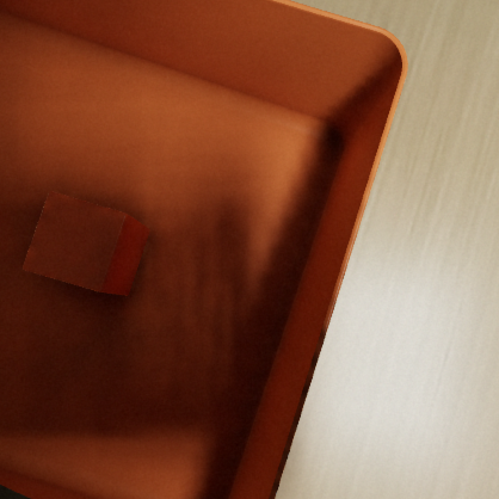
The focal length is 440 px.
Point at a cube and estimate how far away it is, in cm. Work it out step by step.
Location: (62, 251)
Opposite edges: (75, 285), (99, 205)
Span in pixels = √((99 − 75)² + (285 − 205)²) = 84 px
Real span ≈ 3.0 cm
Depth = focal length × real span / span in pixels = 440 × 3.0 / 84 = 15.7 cm
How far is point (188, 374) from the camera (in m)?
0.186
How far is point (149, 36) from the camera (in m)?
0.170
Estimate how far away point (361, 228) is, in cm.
19.7
